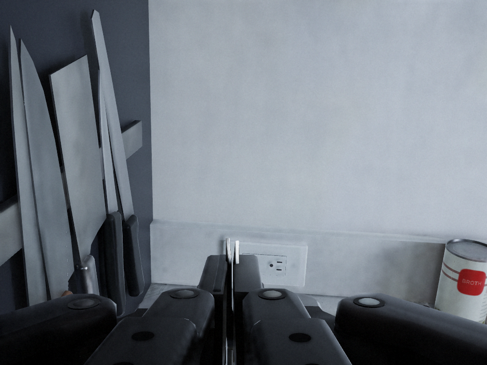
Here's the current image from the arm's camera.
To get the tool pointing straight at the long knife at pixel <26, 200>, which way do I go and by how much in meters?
0.147 m left, 0.002 m up.
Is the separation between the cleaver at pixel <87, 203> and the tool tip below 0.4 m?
Yes.
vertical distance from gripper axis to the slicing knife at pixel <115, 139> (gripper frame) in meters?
0.044 m up.
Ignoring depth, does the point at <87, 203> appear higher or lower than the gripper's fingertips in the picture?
Higher.
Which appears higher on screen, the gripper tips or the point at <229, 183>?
The point at <229, 183>.
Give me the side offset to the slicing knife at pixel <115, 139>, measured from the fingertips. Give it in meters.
0.134 m left.
